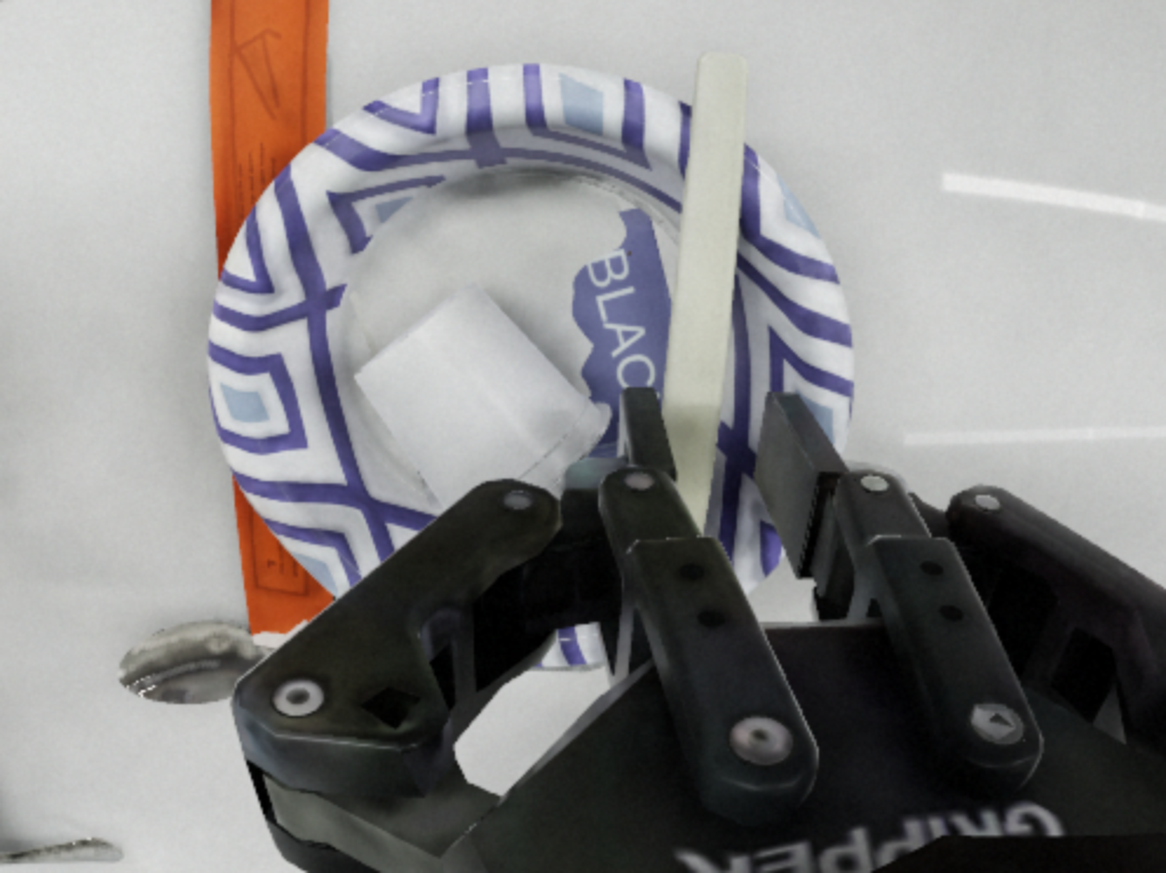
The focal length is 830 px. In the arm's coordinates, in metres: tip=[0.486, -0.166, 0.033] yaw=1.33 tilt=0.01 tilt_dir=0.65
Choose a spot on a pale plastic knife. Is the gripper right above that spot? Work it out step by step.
Pale plastic knife: pixel (695, 447)
Where the gripper would land: (694, 404)
Offset right in the image ≈ 0.002 m
Offset up in the image ≈ -0.011 m
Image right, in the arm's axes = (cos(yaw), sin(yaw)) = (cos(1.33), sin(1.33)) = (0.238, 0.971)
Image up, in the arm's axes = (-sin(yaw), cos(yaw)) = (-0.971, 0.238)
Move = offset right × image right + offset up × image up = 0.002 × (0.238, 0.971) + (-0.011) × (-0.971, 0.238) = (0.011, -0.001) m
Goal = tip + move = (0.486, -0.166) + (0.011, -0.001) = (0.497, -0.167) m
Distance to move = √(0.011² + (-0.001)²) = 0.011 m
Lined up (within 0.02 m)? 0.011 < 0.02, so yes
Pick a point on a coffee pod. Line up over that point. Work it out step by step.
Coffee pod: pixel (425, 381)
Where the gripper would land: (694, 404)
Offset right in the image ≈ -0.058 m
Offset up in the image ≈ 0.006 m
Image right, in the arm's axes = (cos(yaw), sin(yaw)) = (cos(1.33), sin(1.33)) = (0.238, 0.971)
Image up, in the arm's axes = (-sin(yaw), cos(yaw)) = (-0.971, 0.238)
Move = offset right × image right + offset up × image up = -0.058 × (0.238, 0.971) + 0.006 × (-0.971, 0.238) = (-0.020, -0.055) m
Goal = tip + move = (0.486, -0.166) + (-0.020, -0.055) = (0.466, -0.221) m
Distance to move = √((-0.020)² + (-0.055)²) = 0.059 m
Lined up to begin with (within 0.02 m)? 0.059 ≥ 0.02, so no
